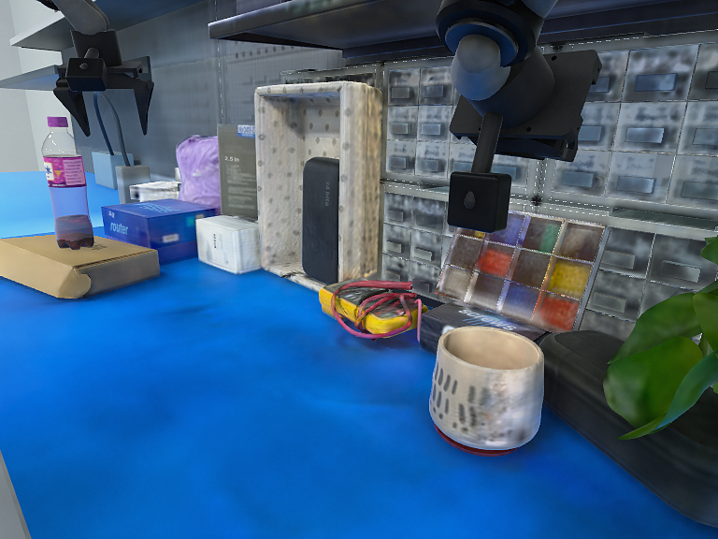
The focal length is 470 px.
The green potted plant seen at (677, 372) — depth?
[A] 198 mm [B] 329 mm
Answer: B
Is the plastic drink bottle seen at (74, 234) or the clear parts box seen at (523, 270) the nearer one?
[A] the plastic drink bottle [B] the clear parts box
Answer: B
From where this photo was taken, how far away is the surface at (573, 392)?
[A] 141 mm [B] 251 mm [C] 79 mm [D] 446 mm
Answer: D
How far is the surface at (642, 416) from where the picture was taken?
[A] 87 mm [B] 174 mm [C] 44 mm [D] 347 mm
Answer: D
